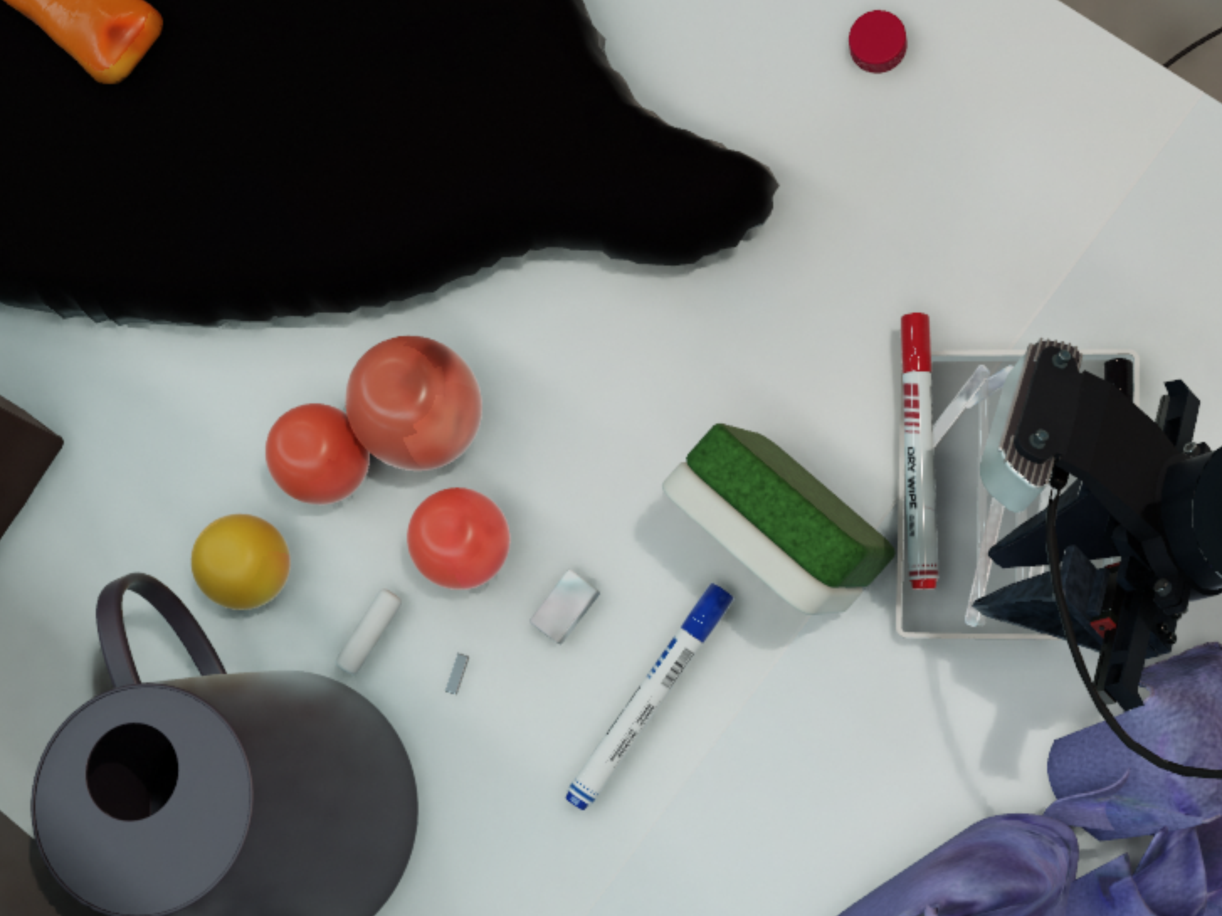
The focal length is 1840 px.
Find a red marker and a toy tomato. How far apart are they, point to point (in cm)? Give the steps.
Red marker: pixel (915, 473), depth: about 94.6 cm
Toy tomato: pixel (419, 415), depth: about 93.8 cm
Offset across the image: about 25.5 cm
Depth offset = 94.6 - 93.8 = 0.8 cm
Distance = sqrt(offset across the image^2 + depth offset^2) = sqrt(25.5^2 + 0.8^2) = 25.5 cm
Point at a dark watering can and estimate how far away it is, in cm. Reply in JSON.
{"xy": [133, 797], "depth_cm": 97.5}
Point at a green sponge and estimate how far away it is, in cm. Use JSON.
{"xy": [805, 515], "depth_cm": 87.8}
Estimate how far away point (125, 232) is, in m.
0.993
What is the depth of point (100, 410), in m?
1.042
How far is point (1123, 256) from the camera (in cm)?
96.8
